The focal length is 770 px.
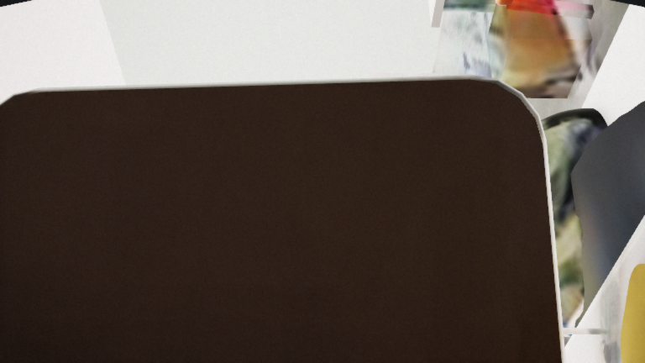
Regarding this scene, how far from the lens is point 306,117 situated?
10.4 centimetres

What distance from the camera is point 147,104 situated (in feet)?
0.341

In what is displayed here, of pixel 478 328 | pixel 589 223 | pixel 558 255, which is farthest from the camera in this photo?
pixel 558 255

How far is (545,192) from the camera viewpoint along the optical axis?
0.102 metres

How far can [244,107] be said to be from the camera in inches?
4.09

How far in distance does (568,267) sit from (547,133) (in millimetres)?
169

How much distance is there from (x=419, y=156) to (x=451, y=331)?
2.3cm

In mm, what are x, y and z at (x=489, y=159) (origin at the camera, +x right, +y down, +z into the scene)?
(22, -3, 103)

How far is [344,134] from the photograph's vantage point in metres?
0.104

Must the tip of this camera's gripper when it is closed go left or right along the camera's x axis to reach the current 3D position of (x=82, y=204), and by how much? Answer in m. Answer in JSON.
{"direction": "left", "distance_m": 0.024}

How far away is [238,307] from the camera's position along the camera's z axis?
0.100m

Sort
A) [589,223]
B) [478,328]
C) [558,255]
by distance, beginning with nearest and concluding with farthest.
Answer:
[478,328]
[589,223]
[558,255]

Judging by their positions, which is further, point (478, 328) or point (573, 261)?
point (573, 261)

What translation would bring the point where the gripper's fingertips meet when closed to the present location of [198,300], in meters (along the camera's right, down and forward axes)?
(-0.008, 0.000, -0.001)

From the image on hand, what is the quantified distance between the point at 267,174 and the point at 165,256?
0.017 metres

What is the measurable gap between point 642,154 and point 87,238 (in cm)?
71.9

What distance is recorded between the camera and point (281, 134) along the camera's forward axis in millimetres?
104

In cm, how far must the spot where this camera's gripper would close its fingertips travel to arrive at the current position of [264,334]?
0.5

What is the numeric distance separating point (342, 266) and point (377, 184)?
0.012 meters

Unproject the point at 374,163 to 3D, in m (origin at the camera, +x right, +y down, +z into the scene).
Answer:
(0.007, -0.002, 0.103)

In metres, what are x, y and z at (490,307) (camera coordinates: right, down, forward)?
(0.022, 0.016, 0.100)

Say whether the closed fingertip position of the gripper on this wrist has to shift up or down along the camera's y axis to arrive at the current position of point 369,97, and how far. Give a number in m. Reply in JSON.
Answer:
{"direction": "up", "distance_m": 0.027}

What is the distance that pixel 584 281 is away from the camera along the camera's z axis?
0.844 m

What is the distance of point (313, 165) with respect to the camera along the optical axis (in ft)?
0.338

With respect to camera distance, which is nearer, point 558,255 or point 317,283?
point 317,283

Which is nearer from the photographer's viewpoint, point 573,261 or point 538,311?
point 538,311
